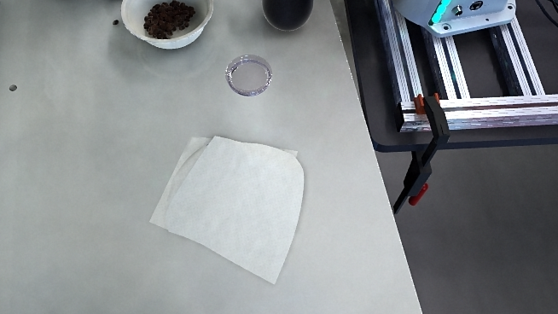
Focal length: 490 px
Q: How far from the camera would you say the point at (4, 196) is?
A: 726 millimeters
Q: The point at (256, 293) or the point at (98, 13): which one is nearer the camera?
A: the point at (256, 293)
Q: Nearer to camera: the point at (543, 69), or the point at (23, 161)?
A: the point at (23, 161)
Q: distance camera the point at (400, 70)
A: 828 millimeters
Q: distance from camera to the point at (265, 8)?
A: 815 millimeters
